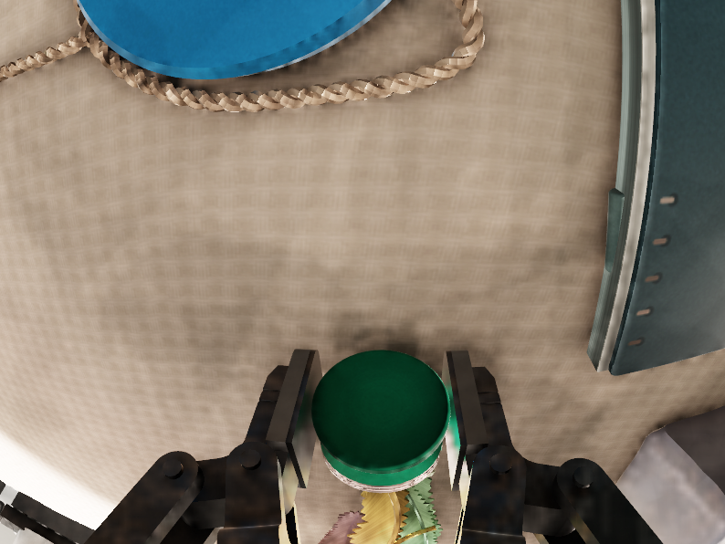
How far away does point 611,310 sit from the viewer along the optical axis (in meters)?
0.108

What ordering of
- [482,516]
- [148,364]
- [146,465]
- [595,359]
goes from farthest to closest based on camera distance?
[146,465] > [148,364] > [595,359] > [482,516]

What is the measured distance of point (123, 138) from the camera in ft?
0.349

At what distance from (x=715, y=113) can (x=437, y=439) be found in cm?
11.5

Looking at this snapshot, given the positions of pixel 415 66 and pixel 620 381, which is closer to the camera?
pixel 415 66

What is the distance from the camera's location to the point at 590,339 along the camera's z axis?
12.5cm

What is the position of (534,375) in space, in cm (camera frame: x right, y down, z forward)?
(6.3, 3.9, 13.8)

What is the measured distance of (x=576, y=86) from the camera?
0.293ft

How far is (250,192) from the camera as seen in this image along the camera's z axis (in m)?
0.112

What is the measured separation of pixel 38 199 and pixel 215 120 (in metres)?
0.085

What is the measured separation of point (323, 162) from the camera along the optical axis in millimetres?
106

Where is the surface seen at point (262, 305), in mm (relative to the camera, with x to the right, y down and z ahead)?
(-33, 11, 131)

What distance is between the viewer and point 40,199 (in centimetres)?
11.9

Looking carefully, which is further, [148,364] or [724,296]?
[148,364]

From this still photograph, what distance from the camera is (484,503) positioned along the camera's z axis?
2.81 inches

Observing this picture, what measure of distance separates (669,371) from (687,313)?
0.162 ft

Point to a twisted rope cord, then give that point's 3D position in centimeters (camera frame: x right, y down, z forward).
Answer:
[26, 66], at (-11.3, -6.4, 9.1)

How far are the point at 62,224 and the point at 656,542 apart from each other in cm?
19.6
